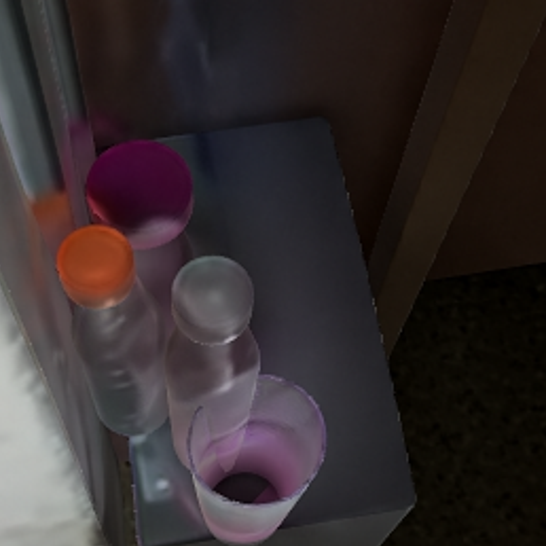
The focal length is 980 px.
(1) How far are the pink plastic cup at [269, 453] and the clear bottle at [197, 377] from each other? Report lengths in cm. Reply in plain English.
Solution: I'd say 12.7 cm.
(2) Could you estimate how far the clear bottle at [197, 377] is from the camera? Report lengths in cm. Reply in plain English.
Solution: The camera is 45.6 cm from the clear bottle at [197, 377].
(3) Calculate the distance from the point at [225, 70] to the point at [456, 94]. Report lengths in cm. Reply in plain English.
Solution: 16.0 cm or so.
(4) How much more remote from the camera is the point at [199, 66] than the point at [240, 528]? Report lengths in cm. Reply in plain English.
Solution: That's about 15.5 cm.
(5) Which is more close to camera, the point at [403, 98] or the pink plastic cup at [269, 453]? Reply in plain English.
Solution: The pink plastic cup at [269, 453], by the look of it.
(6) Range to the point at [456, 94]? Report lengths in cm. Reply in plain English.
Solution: That's 59.5 cm.
